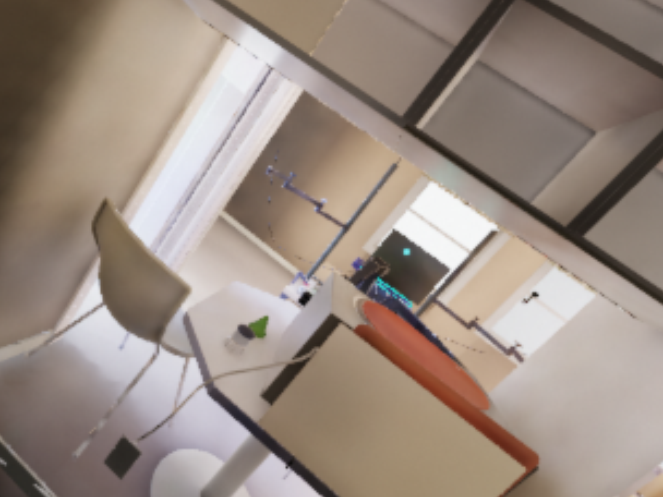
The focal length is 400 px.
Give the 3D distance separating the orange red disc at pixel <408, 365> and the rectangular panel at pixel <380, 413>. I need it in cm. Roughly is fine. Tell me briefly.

My estimate is 12 cm.

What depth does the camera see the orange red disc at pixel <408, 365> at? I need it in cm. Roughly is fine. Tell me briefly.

That's 90 cm.

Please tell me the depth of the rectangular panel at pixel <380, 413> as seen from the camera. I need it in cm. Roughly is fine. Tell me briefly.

88 cm.

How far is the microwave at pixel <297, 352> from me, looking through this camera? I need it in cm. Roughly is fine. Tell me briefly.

92 cm.

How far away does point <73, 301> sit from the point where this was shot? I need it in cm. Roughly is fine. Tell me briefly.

Point <73, 301> sits about 144 cm away.

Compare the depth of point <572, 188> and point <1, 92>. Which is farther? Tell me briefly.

Point <572, 188> is the more distant one.

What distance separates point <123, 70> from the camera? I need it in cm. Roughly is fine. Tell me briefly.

I'd estimate 98 cm.

